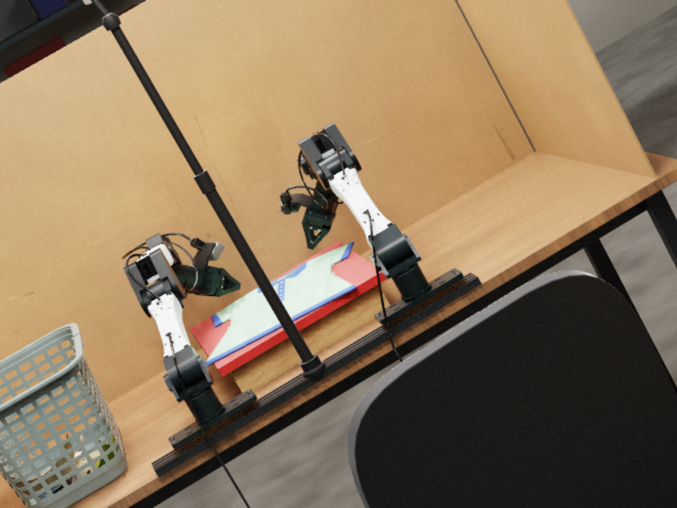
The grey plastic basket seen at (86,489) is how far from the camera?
About 410 centimetres.
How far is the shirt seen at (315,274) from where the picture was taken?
446 centimetres, roughly.
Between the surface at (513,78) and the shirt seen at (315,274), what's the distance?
My estimate is 71 centimetres.
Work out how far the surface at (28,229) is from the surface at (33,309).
It comes to 19 centimetres.
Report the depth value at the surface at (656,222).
Around 417 centimetres.
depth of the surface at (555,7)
It's roughly 410 centimetres from the lens.
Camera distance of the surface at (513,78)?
About 469 centimetres from the camera.
